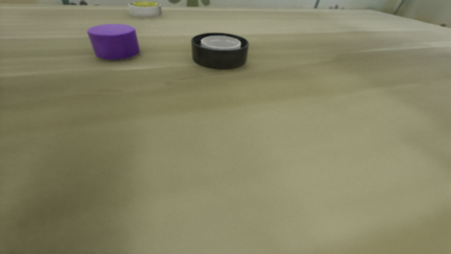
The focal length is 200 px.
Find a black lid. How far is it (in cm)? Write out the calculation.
Location: (211, 58)
Edge pixels: (191, 49), (247, 53)
Span in the image = √((247 - 191)² + (53 - 49)²) = 56 px
Real span ≈ 4.1 cm
Depth = focal length × real span / span in the image = 200 × 4.1 / 56 = 14.6 cm
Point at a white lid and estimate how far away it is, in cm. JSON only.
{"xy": [158, 12], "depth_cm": 25.9}
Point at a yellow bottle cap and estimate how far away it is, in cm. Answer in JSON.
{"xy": [141, 3], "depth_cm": 26.6}
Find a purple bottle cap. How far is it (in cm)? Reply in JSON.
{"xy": [124, 46], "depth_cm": 14.1}
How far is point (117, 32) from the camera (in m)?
0.14
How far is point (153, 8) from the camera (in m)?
0.25
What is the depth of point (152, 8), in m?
0.25
